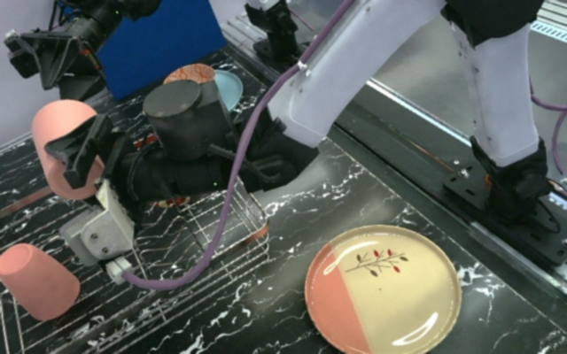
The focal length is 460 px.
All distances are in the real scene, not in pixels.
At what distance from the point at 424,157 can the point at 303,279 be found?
308mm

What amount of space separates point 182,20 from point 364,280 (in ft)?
2.58

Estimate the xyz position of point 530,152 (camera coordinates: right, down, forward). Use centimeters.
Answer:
(29.2, -2.9, 54.8)

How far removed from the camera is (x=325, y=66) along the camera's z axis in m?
0.42

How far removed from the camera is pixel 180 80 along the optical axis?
17.50 inches

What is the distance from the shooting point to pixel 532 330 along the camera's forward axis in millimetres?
574

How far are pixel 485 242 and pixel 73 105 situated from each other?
60.5 cm

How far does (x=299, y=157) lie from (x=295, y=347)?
28.6cm

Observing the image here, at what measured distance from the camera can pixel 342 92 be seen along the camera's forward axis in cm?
43.7

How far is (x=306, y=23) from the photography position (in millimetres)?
1117

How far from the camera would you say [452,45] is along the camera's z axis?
1.01 m

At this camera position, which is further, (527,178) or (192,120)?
(527,178)

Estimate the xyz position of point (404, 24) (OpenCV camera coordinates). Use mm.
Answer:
(104, -131, 397)

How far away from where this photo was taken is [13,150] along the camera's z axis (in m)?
1.05

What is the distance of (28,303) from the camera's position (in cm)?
65.0

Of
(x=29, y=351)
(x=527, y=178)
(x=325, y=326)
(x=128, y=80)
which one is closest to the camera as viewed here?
(x=527, y=178)

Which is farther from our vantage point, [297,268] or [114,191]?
[297,268]
